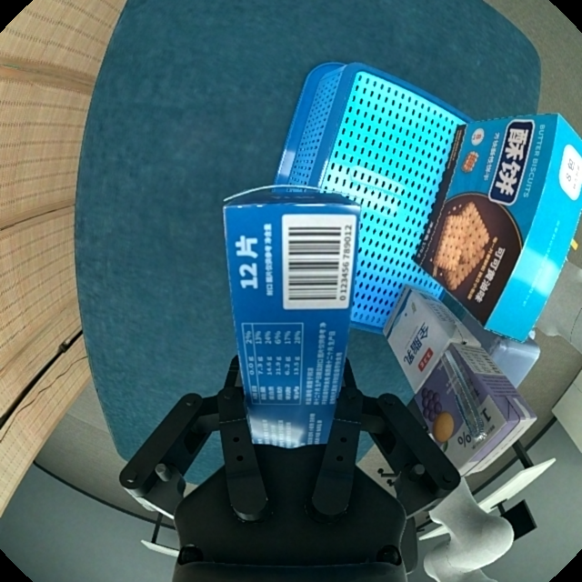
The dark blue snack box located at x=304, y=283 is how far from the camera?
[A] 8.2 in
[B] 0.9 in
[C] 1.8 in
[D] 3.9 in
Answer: [D] 3.9 in
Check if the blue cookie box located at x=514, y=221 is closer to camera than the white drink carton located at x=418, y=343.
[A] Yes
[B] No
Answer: [A] Yes
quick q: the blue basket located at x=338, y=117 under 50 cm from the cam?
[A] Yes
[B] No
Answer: [A] Yes
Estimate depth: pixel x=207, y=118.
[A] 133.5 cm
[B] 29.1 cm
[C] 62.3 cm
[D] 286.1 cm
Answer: [B] 29.1 cm
